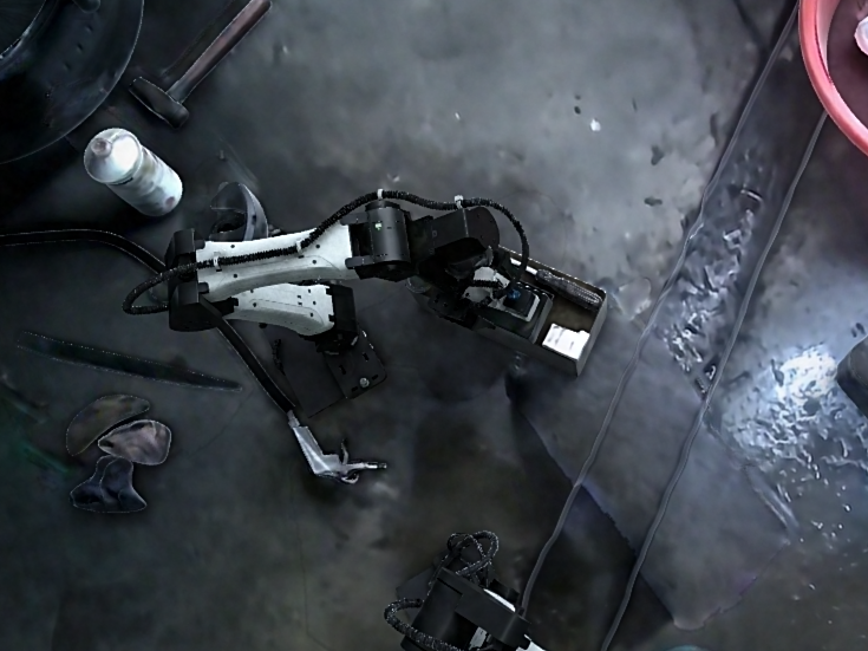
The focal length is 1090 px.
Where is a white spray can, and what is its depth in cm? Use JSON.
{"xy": [126, 160], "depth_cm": 158.6}
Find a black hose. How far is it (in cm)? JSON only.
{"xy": [126, 246], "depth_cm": 172.9}
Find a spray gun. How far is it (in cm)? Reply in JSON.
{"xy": [335, 469], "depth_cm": 159.8}
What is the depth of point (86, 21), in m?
1.689
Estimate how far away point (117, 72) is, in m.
1.796
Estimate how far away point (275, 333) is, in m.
1.674
